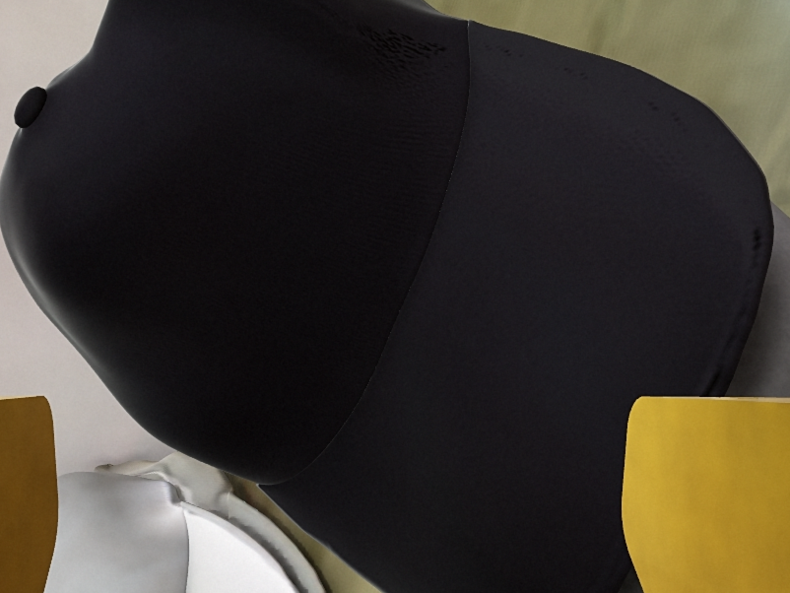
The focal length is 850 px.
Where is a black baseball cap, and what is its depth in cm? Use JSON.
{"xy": [318, 131], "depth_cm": 24.3}
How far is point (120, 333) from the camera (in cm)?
26.3
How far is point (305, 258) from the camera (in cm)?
23.7
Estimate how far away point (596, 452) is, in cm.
17.8
